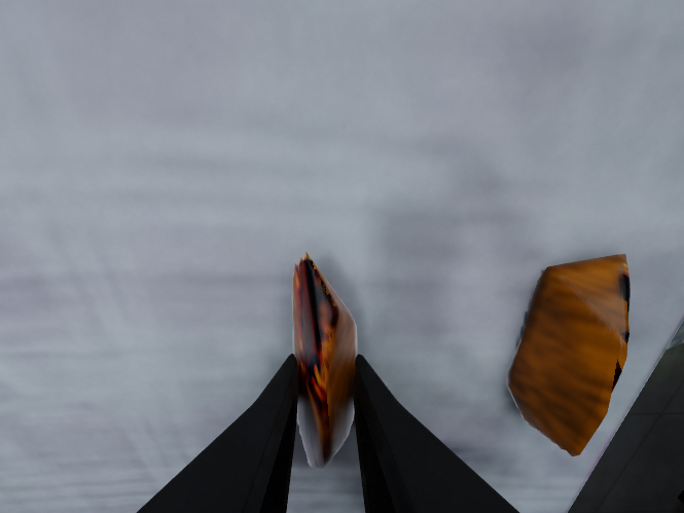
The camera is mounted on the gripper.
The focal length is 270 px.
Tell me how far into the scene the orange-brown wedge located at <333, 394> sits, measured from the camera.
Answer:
About 7.8 centimeters
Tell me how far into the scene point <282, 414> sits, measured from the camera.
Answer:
About 6.9 centimeters
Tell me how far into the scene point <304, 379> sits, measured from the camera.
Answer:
About 8.8 centimeters
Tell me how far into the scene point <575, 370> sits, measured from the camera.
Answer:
About 10.9 centimeters
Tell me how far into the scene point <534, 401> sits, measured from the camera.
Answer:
About 12.5 centimeters
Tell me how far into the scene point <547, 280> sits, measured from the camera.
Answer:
About 11.5 centimeters
